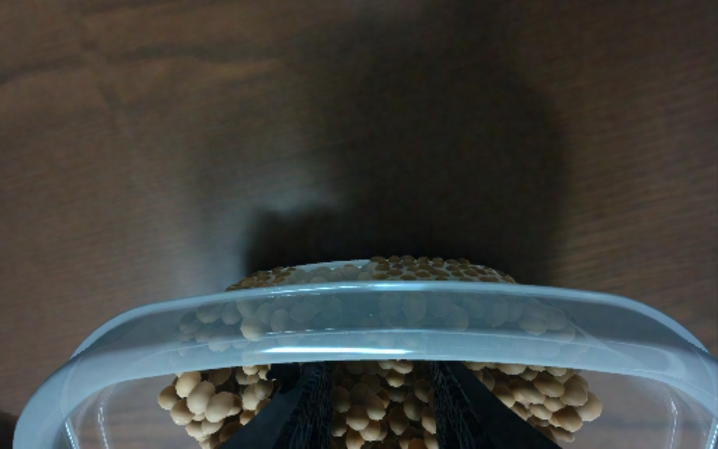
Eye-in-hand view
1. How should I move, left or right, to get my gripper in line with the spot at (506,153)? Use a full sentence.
Compared with the jaws, the spot at (506,153) is off to the right.
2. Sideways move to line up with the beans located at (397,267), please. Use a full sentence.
The left-right offset of the beans located at (397,267) with respect to the end effector is 0.8 centimetres right.
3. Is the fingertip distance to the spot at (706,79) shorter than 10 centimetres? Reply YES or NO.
NO
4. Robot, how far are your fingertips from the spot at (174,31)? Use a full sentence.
The gap from the gripper tips to the spot at (174,31) is around 14.6 centimetres.
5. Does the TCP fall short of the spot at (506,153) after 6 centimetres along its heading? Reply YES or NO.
NO
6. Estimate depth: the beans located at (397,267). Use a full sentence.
The range from the camera to the beans located at (397,267) is 10.3 centimetres.
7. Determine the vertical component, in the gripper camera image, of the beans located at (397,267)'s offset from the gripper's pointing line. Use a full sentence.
To bring the jaws onto the beans located at (397,267) vertically in the wrist view, the gripper should travel 2.6 centimetres up.
